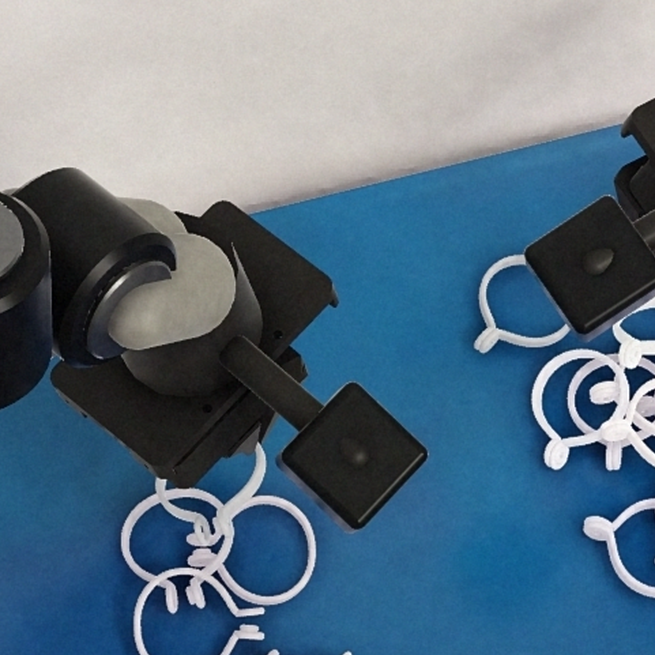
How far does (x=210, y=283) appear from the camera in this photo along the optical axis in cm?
118.6

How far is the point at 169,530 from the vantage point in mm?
1391

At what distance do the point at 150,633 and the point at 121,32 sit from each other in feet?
0.866

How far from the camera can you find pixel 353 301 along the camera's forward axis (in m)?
1.439

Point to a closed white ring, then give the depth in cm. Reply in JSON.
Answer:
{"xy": [609, 429], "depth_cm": 138.6}

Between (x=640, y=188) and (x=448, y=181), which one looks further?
(x=448, y=181)

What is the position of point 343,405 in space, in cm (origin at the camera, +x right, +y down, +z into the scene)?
(0.6, 2.9, 121.4)

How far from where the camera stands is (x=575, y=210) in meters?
1.462

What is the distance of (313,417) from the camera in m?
1.215

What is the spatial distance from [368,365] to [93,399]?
0.669 ft

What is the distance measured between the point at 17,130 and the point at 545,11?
22.9 centimetres

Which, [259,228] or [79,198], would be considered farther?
[259,228]

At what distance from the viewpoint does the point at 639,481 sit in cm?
141.2

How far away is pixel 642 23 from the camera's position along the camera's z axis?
1.407m

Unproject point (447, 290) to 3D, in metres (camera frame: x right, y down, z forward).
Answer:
(0.053, -0.016, 1.443)

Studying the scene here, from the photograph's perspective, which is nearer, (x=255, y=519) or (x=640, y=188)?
(x=640, y=188)

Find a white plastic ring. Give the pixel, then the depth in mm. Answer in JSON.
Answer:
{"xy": [221, 519], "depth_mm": 1320}

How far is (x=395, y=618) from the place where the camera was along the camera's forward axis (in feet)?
4.531

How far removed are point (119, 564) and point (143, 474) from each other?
0.043m
